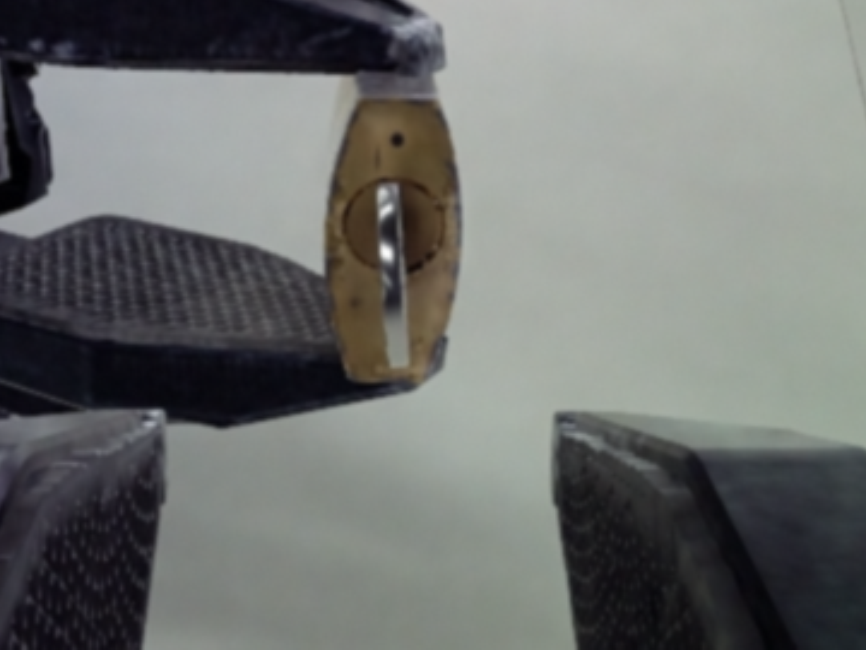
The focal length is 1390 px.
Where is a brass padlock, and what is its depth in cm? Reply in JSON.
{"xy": [407, 193], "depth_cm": 11.1}
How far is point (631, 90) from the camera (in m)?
0.458
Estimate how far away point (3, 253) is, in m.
0.148
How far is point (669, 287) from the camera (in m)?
0.387
